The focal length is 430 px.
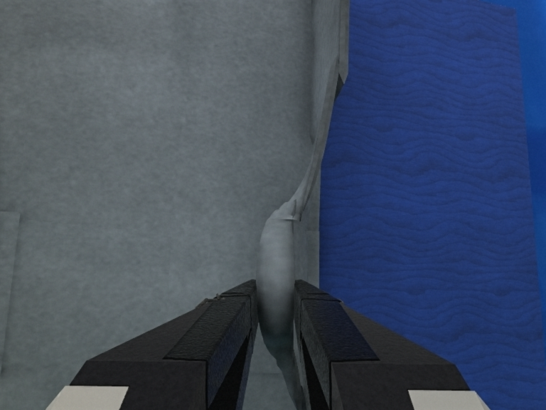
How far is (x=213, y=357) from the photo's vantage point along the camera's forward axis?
8.8 centimetres

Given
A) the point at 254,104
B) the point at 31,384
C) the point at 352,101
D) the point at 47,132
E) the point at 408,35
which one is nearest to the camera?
the point at 31,384

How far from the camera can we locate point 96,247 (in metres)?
0.226

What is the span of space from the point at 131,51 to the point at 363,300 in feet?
0.664

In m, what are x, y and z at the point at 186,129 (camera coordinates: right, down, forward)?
(-0.050, -0.044, 0.251)

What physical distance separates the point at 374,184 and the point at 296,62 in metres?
0.093

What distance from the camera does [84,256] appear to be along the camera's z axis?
0.733ft

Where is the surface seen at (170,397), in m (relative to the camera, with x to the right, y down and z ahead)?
(-0.018, 0.034, 0.075)

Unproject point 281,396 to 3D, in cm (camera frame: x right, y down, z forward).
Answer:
(0.5, 10.4, 23.3)

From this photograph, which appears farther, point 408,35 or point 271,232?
point 408,35

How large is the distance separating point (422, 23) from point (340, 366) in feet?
0.980

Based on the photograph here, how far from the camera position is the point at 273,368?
23.3 centimetres

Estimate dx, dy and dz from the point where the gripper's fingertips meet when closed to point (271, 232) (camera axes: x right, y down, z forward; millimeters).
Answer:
(-2, -19, -6)

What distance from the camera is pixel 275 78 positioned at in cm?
27.0

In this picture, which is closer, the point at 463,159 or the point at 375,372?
the point at 375,372

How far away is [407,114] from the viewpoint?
11.60 inches

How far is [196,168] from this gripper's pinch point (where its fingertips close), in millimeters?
112

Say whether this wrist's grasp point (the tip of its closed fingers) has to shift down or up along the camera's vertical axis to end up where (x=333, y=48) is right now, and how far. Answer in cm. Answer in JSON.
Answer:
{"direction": "up", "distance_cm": 10.5}

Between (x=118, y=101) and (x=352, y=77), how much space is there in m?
0.151

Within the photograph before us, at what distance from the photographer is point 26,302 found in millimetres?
213

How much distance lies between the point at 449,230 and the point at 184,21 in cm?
21.6

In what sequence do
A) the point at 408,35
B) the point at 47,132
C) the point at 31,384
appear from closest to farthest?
the point at 31,384, the point at 47,132, the point at 408,35

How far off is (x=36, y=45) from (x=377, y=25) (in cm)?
21.8

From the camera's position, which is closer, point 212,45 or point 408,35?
point 212,45

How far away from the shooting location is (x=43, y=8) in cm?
24.4

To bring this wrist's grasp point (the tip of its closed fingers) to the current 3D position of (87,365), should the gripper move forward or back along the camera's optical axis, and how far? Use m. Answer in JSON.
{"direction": "back", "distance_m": 0.075}

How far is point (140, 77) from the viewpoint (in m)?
0.250
